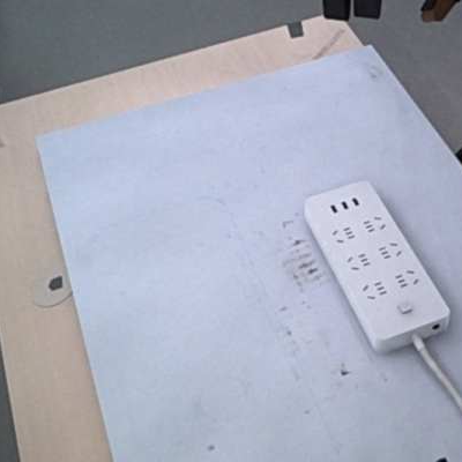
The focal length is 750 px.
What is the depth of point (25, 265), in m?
0.912
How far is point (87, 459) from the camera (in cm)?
75.3
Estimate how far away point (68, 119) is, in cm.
107.6
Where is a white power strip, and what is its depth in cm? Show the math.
Position in the image: (338, 221)
Edges: (341, 286), (410, 249)
Apparent span = sqrt((410 - 341)**2 + (286 - 249)**2) = 78 px
Real span ~ 8.9 cm
Depth = focal length * real span / apparent span = 750 * 8.9 / 78 = 85.6 cm
